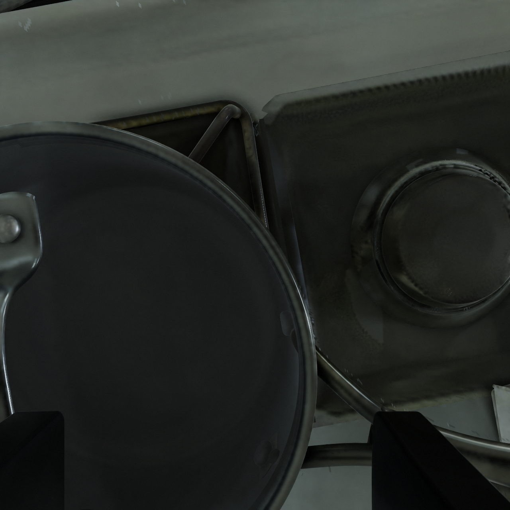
Query: What about pixel column 206, row 176, within 20 cm of the jaw tips? Yes or no?
Result: Yes.
Query: Is pixel column 485, row 96 right of the gripper or left of it?
Result: right
Query: Quick one: gripper-relative move to the burner cap at column 452, row 232, all three components, in centimetres?
Result: 12.6 to the right, 4.1 up and 18.9 forward
Query: Euclidean distance, fingertips → pixel column 307, row 148, in centimetres?
Result: 24.3
Query: Going 10 cm along the direction the fingers point: short of the stove grate at column 228, row 107 still? Yes or no?
Result: Yes.
Query: In the gripper frame, how far must I translate up or down so I'm aligned with the stove grate at column 228, row 107, in centimetres?
Result: 11.0 up
Query: fingertips to pixel column 485, row 96, forward component along the gripper's axis only, in centimetres?
Result: 21.7
